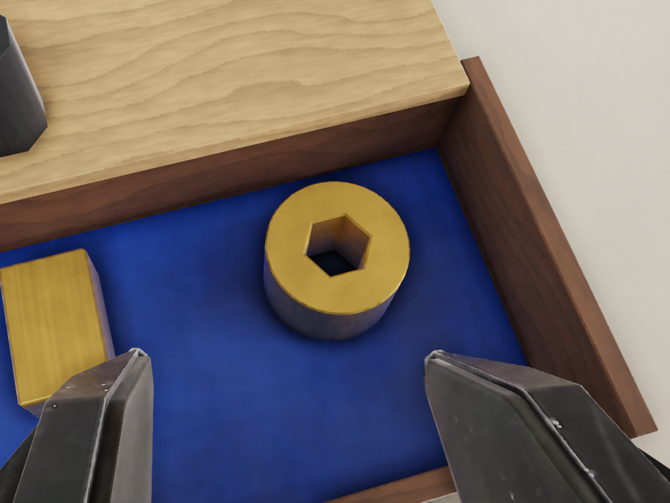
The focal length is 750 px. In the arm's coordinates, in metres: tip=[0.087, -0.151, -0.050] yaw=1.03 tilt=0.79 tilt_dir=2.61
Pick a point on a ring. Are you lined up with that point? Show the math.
Ring: at (324, 298)
Spot straight below the gripper: (275, 419)
Gap right in the picture ≈ 0.009 m
Gap up in the picture ≈ 0.017 m
Picture right, in the arm's axes = (cos(yaw), sin(yaw)) = (cos(1.03), sin(1.03)) = (0.515, 0.857)
Picture up, in the arm's axes = (-sin(yaw), cos(yaw)) = (-0.857, 0.515)
Move = gap right × picture right + gap up × picture up = 0.009 × (0.515, 0.857) + 0.017 × (-0.857, 0.515) = (-0.010, 0.016) m
New position = tip + move = (0.087, -0.151) + (-0.010, 0.016) = (0.077, -0.135) m
Length of the move = √((-0.010)² + 0.016²) = 0.019 m
Lined up (within 0.02 m)? 0.019 < 0.02, so yes
